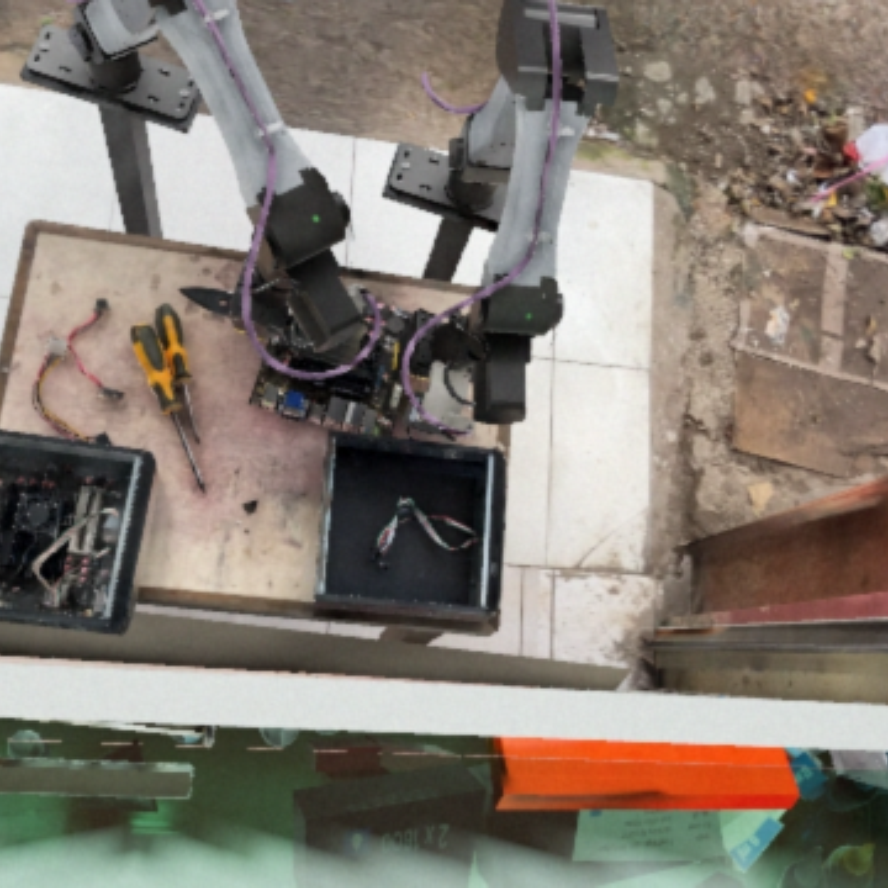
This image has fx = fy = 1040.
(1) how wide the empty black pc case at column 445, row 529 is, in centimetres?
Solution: Roughly 20 centimeters.
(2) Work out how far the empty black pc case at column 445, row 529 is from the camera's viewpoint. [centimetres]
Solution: Maybe 121 centimeters.
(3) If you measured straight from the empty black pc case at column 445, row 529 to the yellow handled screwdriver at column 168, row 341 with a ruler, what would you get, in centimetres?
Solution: Estimated: 38 centimeters.
